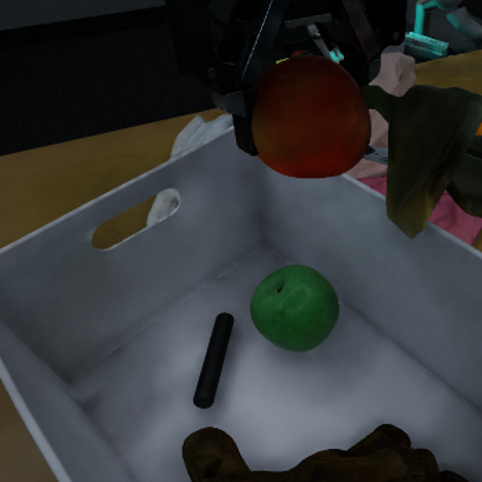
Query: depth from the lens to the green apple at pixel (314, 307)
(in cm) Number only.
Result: 44.6
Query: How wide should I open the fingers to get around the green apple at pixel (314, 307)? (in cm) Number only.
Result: 7.5
